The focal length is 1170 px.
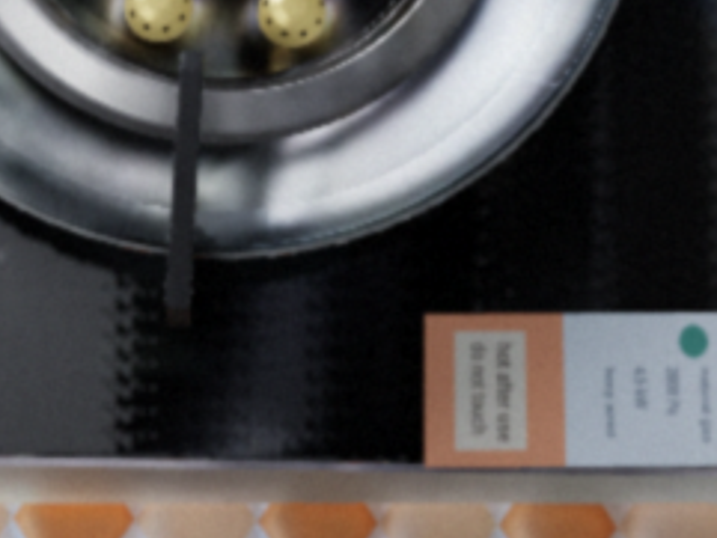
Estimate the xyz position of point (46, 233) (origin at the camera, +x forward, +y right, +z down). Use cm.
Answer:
(35.4, -9.6, -1.1)

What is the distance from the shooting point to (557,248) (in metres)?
0.38

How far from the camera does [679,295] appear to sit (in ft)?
1.26

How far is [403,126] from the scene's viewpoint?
354 mm

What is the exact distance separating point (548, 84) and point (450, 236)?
5.6cm

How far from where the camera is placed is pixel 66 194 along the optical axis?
32.9 cm

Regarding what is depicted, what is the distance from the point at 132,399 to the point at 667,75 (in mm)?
200

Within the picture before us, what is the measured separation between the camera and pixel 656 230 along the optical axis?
0.39m

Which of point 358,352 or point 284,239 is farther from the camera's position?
point 358,352

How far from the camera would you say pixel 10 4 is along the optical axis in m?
0.34

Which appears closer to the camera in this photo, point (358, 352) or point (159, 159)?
point (159, 159)

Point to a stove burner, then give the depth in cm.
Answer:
(159,185), 33.9 cm

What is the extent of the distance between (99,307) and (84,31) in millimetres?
84

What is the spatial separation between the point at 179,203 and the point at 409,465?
0.12 m

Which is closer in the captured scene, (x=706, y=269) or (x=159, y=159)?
(x=159, y=159)

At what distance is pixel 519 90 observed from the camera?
0.35m

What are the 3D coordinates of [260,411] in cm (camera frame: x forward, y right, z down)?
(35.8, -3.0, 4.4)

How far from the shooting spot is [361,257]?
37.0 centimetres
